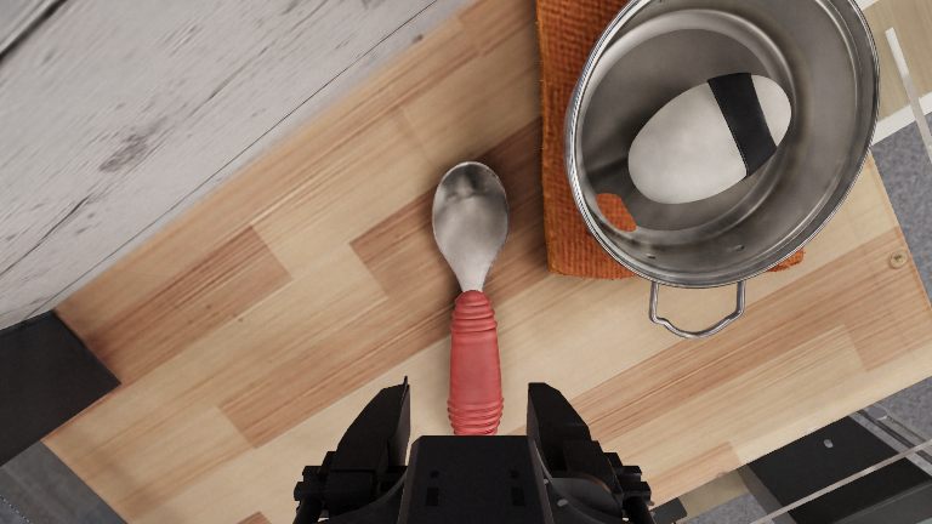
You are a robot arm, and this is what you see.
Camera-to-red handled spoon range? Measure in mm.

approximately 187 millimetres

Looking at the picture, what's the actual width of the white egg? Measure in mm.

approximately 35 millimetres

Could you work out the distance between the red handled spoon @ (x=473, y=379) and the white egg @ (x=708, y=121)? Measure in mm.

approximately 129 millimetres

